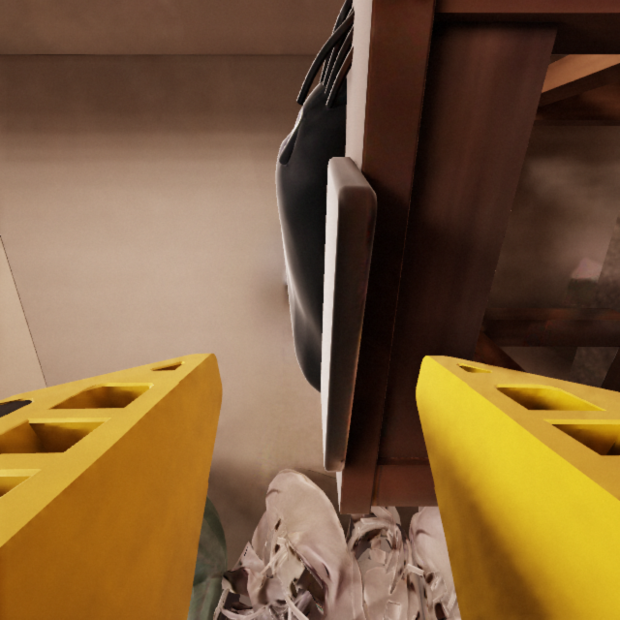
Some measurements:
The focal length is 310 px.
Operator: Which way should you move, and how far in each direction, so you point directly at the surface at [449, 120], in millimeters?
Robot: right 57mm / up 63mm
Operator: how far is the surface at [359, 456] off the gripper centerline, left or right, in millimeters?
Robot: right 30mm
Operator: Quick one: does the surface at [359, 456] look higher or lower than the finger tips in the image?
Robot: lower
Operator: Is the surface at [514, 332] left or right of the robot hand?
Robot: right
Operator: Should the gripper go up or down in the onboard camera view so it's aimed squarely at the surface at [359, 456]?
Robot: down
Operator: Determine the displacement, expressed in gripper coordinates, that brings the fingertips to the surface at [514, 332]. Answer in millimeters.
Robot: right 280mm / down 172mm / forward 295mm
